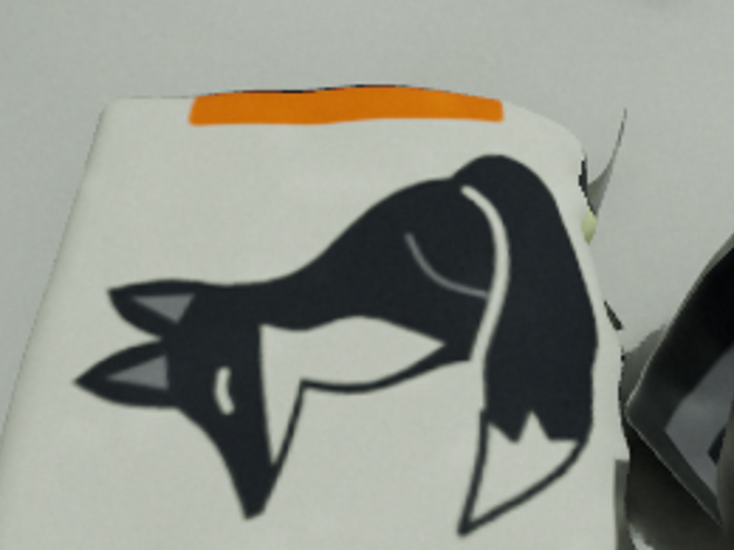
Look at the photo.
Input: Please report how much more distance separates the camera from the surface at (x=247, y=97) than from the surface at (x=182, y=359).
A: 2.9 inches B: 1.6 inches C: 0.8 inches D: 5.3 inches
Output: C
Input: Please report the distance between the lens and the surface at (x=529, y=509).
A: 1.8 inches B: 8.4 inches C: 18.1 inches D: 3.9 inches
Output: D
Input: From the camera, how far is the surface at (x=29, y=74)?
A: 17.3 inches B: 9.6 inches
Output: B
Input: Given the surface at (x=405, y=29) and the surface at (x=1, y=365), return the one closer to the camera.
A: the surface at (x=1, y=365) B: the surface at (x=405, y=29)
Output: A
